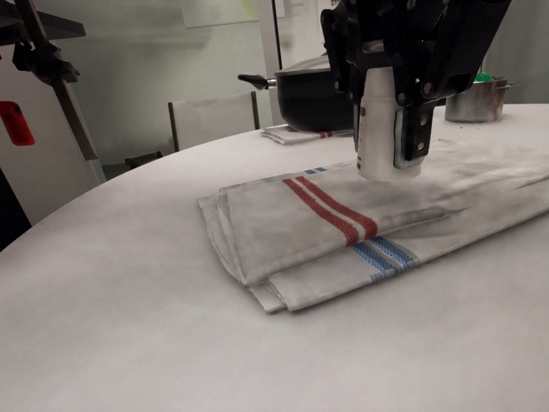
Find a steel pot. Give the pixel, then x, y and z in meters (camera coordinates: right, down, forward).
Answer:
[490,93], at (0.353, -0.183, 0.472)

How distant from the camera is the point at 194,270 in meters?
0.211

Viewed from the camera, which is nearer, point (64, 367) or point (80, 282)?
point (64, 367)

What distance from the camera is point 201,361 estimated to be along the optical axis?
0.463ft

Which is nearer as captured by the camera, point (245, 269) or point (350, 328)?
point (350, 328)

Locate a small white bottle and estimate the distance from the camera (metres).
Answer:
[370, 161], 0.200 metres

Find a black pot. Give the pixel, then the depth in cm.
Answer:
[320, 110], 51.1 cm

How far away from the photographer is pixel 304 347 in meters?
0.139

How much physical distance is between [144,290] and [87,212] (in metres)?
0.196

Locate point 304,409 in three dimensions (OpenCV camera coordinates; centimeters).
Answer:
(1.2, 7.6, 11.4)

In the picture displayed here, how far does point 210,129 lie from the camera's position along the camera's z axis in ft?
5.164

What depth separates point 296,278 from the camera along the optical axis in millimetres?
173

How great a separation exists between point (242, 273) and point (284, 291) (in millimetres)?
30

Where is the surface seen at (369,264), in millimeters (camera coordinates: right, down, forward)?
(57, 34, 176)

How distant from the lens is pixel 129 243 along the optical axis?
0.261 m

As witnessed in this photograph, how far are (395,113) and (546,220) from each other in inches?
5.49

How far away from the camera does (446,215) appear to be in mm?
216

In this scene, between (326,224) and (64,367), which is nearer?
(64,367)

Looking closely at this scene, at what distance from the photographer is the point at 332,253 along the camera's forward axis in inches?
7.48

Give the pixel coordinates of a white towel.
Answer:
(385, 255)

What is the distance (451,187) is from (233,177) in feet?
0.819
